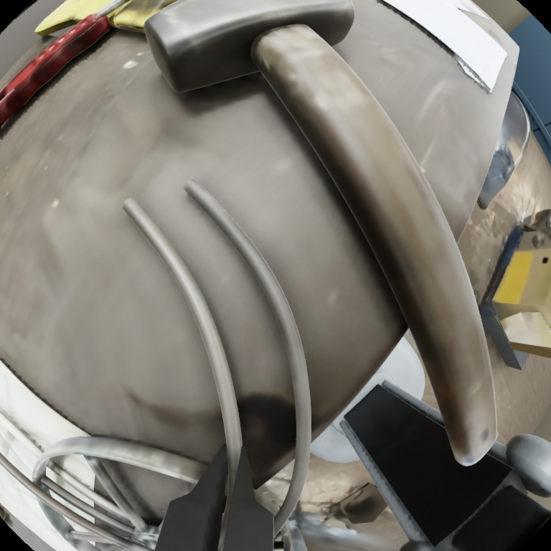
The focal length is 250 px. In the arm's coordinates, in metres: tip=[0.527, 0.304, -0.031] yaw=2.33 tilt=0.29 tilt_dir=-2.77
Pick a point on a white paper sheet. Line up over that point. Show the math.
White paper sheet: pixel (488, 84)
Going straight down, the gripper lands at: (236, 427)
Offset right in the image ≈ 0.206 m
Offset up in the image ≈ 0.236 m
Image right, in the arm's axes = (cos(yaw), sin(yaw)) = (cos(2.33), sin(2.33)) = (-0.688, 0.725)
Image up, in the arm's axes = (-sin(yaw), cos(yaw)) = (-0.725, -0.688)
Move = offset right × image right + offset up × image up = 0.206 × (-0.688, 0.725) + 0.236 × (-0.725, -0.688) = (-0.313, -0.013) m
Target = tip + move = (0.527, 0.304) + (-0.313, -0.013) = (0.214, 0.291) m
Length of the move = √((-0.313)² + (-0.013)²) = 0.313 m
Lined up to begin with (within 0.02 m)? 0.313 ≥ 0.02, so no
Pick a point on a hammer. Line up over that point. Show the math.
Hammer: pixel (347, 118)
Going straight down, the gripper lands at: (236, 427)
Offset right in the image ≈ 0.040 m
Offset up in the image ≈ 0.122 m
Image right, in the arm's axes = (cos(yaw), sin(yaw)) = (cos(2.33), sin(2.33)) = (-0.688, 0.725)
Image up, in the arm's axes = (-sin(yaw), cos(yaw)) = (-0.725, -0.688)
Move = offset right × image right + offset up × image up = 0.040 × (-0.688, 0.725) + 0.122 × (-0.725, -0.688) = (-0.116, -0.055) m
Target = tip + move = (0.527, 0.304) + (-0.116, -0.055) = (0.411, 0.249) m
Length of the move = √((-0.116)² + (-0.055)²) = 0.128 m
Lined up to begin with (within 0.02 m)? 0.128 ≥ 0.02, so no
